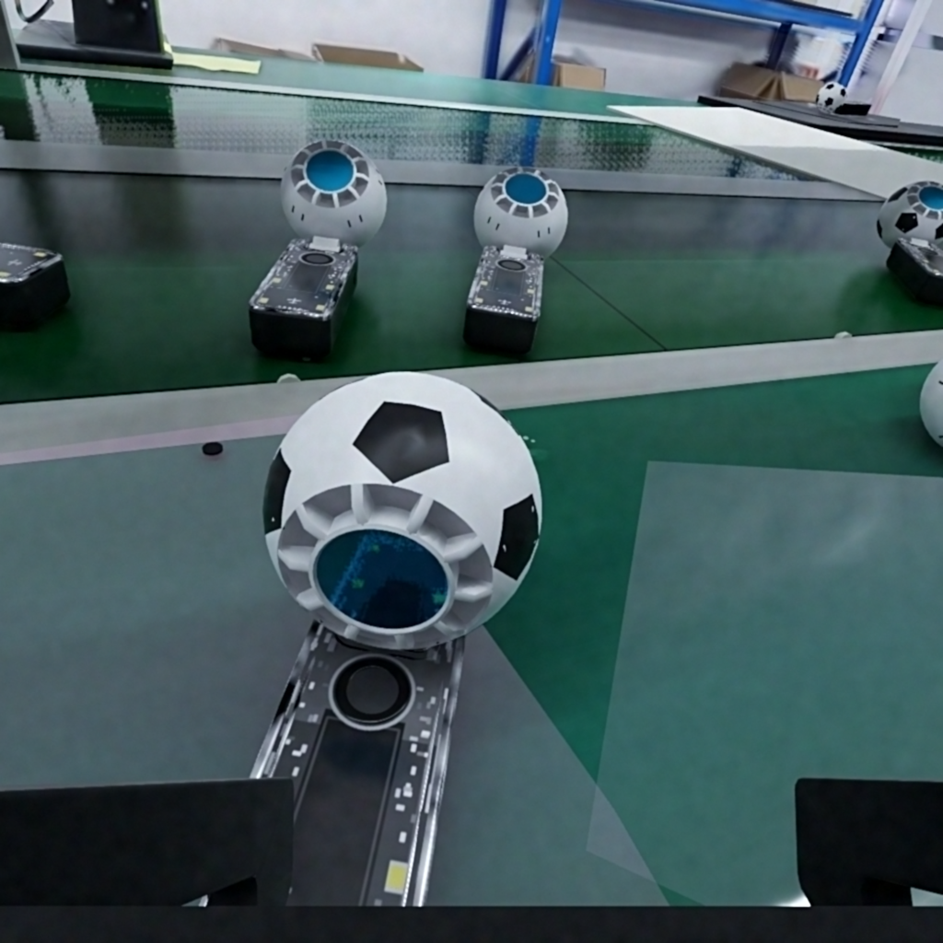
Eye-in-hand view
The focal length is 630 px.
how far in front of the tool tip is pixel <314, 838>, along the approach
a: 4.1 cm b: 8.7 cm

a: 4.1 cm

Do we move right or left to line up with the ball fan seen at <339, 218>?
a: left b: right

a: left

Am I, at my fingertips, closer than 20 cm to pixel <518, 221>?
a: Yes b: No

b: No

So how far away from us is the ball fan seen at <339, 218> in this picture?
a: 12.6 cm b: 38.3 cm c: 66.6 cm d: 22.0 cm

b: 38.3 cm

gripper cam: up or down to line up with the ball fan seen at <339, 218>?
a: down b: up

b: up

